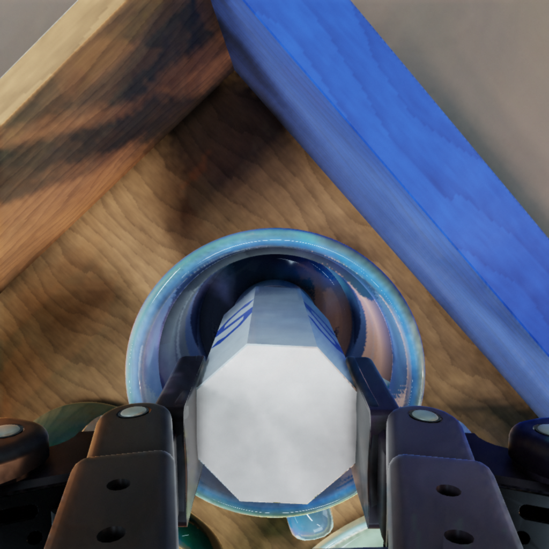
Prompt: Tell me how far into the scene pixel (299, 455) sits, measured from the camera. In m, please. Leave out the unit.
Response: 0.113

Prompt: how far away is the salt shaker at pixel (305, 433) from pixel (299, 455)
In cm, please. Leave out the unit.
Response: 0.5

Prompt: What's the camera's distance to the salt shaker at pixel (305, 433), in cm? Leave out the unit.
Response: 11.2

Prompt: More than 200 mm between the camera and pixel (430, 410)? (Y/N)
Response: N

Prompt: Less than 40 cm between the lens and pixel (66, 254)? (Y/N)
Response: Y

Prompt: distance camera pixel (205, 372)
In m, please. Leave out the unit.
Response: 0.118

